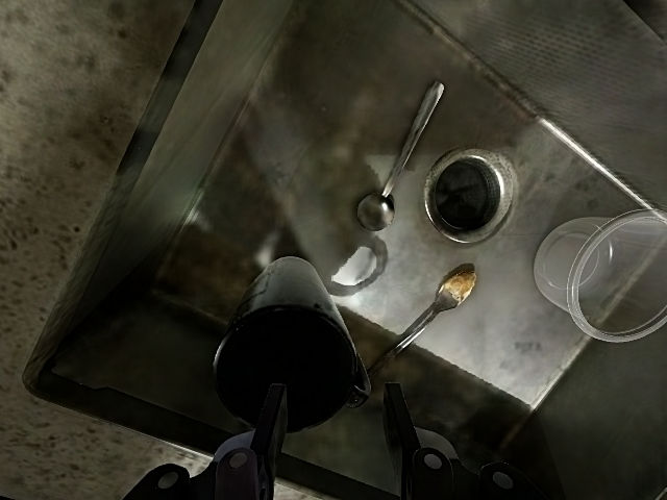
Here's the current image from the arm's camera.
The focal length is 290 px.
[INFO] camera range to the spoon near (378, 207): 32.6 centimetres.
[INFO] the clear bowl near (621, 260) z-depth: 36.0 centimetres.
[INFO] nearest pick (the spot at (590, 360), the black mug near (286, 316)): The black mug near (286, 316).
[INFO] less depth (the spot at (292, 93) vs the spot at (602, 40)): The spot at (602, 40).
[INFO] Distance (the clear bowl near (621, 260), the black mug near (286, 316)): 41.1 centimetres.
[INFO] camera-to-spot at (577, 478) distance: 33.7 centimetres.
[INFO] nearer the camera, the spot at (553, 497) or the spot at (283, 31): The spot at (283, 31).
